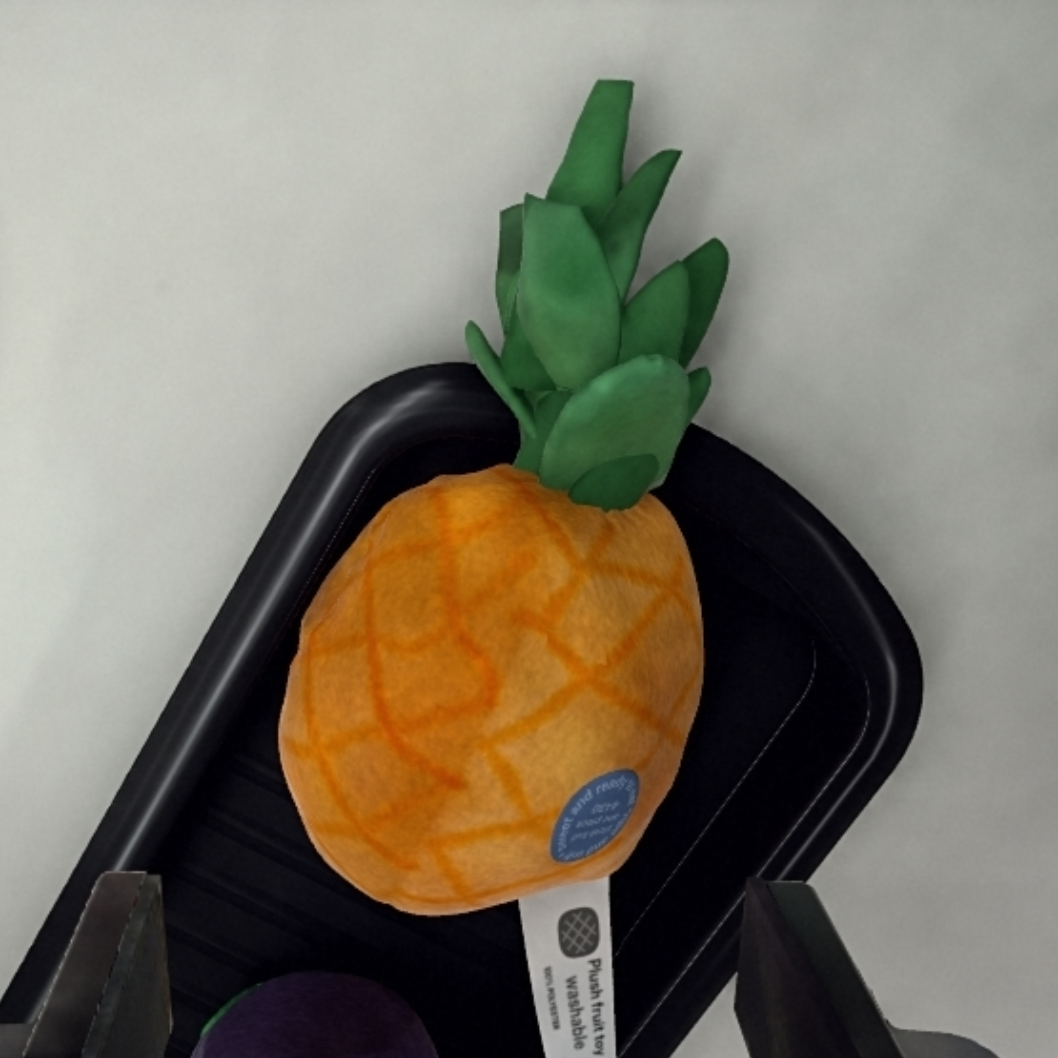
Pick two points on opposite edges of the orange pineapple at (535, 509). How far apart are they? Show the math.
Actual size: about 16.1 cm
Opposite edges: (440, 914), (632, 98)
Size in the image = sqrt((632 - 440)^2 + (914 - 98)^2) = 838 px
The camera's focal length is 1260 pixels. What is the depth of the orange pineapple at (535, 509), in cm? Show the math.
Depth = focal length * actual size / size in the image = 1260 * 16.1 / 838 = 24.2 cm
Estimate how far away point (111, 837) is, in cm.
29.5
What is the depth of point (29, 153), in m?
0.274
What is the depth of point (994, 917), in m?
0.336
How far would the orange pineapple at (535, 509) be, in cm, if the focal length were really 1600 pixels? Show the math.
Depth = focal length * actual size / size in the image = 1600 * 16.1 / 838 = 30.7 cm
